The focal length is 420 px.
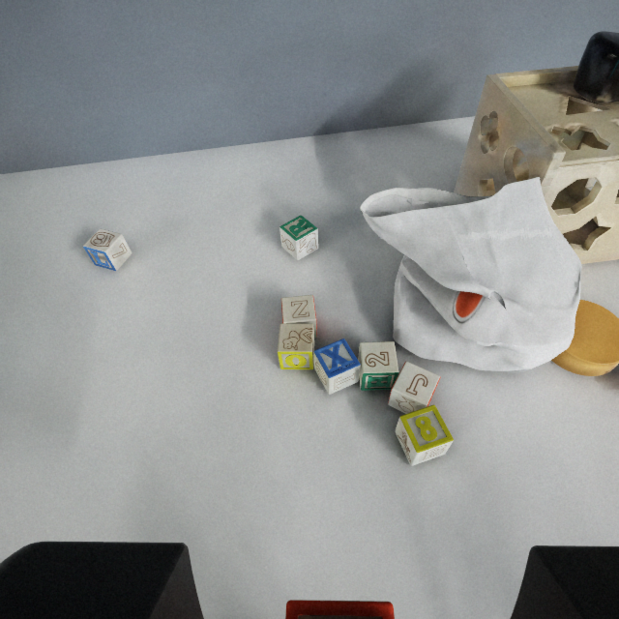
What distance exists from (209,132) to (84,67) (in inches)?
6.30

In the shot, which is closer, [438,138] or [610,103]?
[610,103]

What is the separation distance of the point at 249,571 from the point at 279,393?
133mm

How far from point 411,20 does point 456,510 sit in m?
0.55

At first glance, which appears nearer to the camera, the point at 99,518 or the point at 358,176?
the point at 99,518

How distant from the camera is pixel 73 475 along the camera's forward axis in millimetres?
332

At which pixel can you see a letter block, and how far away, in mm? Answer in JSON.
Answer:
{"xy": [408, 397], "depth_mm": 330}

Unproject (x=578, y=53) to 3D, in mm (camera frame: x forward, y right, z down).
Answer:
(587, 373, -355)

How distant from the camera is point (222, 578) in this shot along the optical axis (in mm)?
286

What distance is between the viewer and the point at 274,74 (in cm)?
54.4

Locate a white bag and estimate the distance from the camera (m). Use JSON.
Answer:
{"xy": [449, 286], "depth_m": 0.337}

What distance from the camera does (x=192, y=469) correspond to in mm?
331

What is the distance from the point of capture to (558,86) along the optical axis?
1.357 feet

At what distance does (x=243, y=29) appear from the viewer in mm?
499

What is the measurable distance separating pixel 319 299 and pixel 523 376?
0.655 ft

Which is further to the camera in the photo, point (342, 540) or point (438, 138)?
point (438, 138)

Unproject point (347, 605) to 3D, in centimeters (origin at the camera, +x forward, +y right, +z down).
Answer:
(11.7, 1.1, 8.2)

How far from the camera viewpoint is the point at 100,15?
46.7 cm

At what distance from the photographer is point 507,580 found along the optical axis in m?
0.28
